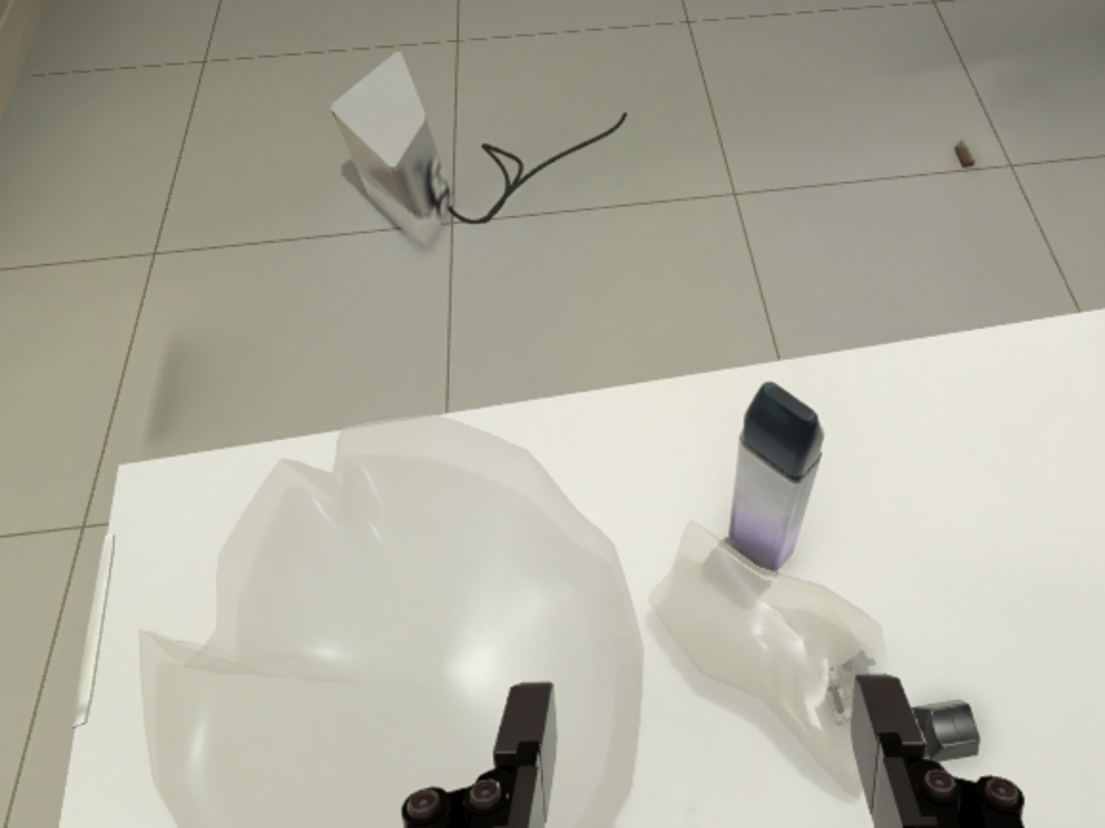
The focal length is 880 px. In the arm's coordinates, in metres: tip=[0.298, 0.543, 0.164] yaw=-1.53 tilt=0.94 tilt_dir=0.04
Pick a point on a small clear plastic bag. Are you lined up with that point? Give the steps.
Small clear plastic bag: pixel (784, 620)
Spot straight below the gripper: (697, 792)
Gap right in the image ≈ 0.030 m
Gap up in the image ≈ 0.047 m
Image right, in the arm's axes = (cos(yaw), sin(yaw)) = (cos(-1.53), sin(-1.53)) = (0.041, -0.999)
Image up, in the arm's axes = (-sin(yaw), cos(yaw)) = (0.999, 0.041)
Move = gap right · image right + gap up · image up = 0.030 · (0.041, -0.999) + 0.047 · (0.999, 0.041) = (0.048, -0.028) m
New position = tip + move = (0.298, 0.543) + (0.048, -0.028) = (0.346, 0.515) m
Distance to move = √(0.048² + (-0.028)²) = 0.056 m
Lined up (within 0.02 m)? 0.056 ≥ 0.02, so no
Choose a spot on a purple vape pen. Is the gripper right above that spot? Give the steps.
Purple vape pen: pixel (775, 524)
Spot straight below the gripper: (697, 792)
Gap right in the image ≈ 0.028 m
Gap up in the image ≈ 0.075 m
Image right, in the arm's axes = (cos(yaw), sin(yaw)) = (cos(-1.53), sin(-1.53)) = (0.041, -0.999)
Image up, in the arm's axes = (-sin(yaw), cos(yaw)) = (0.999, 0.041)
Move = gap right · image right + gap up · image up = 0.028 · (0.041, -0.999) + 0.075 · (0.999, 0.041) = (0.076, -0.025) m
New position = tip + move = (0.298, 0.543) + (0.076, -0.025) = (0.374, 0.518) m
Distance to move = √(0.076² + (-0.025)²) = 0.080 m
Lined up (within 0.02 m)? 0.080 ≥ 0.02, so no
